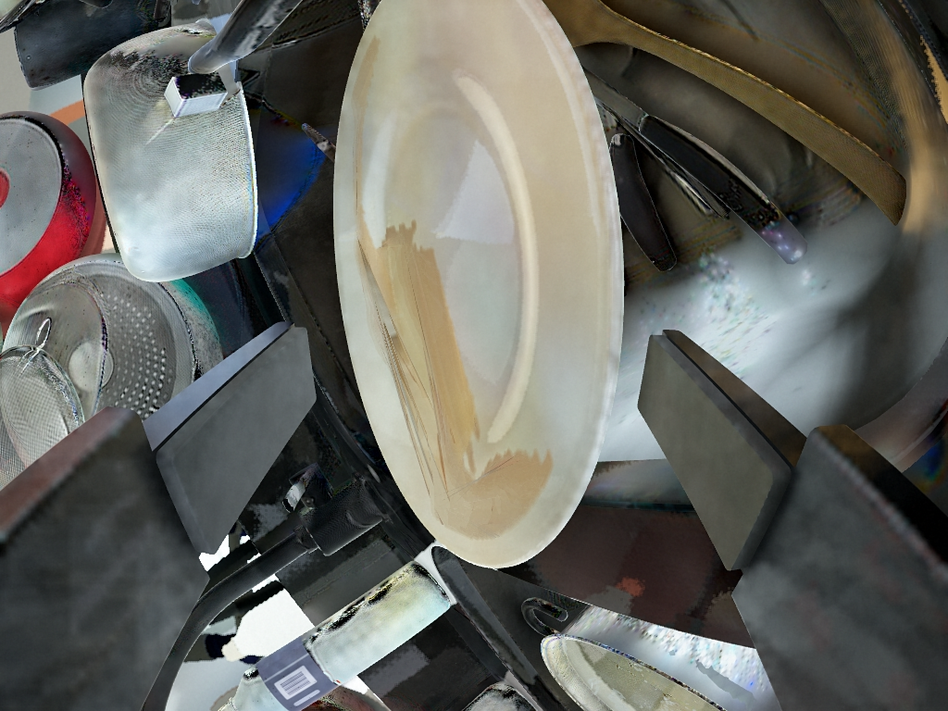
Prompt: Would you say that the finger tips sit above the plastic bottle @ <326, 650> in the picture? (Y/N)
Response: Y

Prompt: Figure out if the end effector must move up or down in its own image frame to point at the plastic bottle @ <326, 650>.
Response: Down

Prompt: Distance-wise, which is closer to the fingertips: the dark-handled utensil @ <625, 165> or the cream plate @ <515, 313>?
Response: The cream plate

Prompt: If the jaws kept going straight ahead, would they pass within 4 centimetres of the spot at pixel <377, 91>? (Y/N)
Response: N

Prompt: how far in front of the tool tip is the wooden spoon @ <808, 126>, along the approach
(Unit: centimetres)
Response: 7.2 centimetres

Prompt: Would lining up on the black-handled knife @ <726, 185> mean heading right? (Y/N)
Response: Y

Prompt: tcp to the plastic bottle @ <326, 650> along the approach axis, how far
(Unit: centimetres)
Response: 9.2 centimetres

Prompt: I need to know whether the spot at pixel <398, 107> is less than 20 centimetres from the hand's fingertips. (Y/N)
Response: Y

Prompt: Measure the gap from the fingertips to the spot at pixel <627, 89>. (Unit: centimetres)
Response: 19.6 centimetres

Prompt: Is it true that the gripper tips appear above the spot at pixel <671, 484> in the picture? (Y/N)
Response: Y

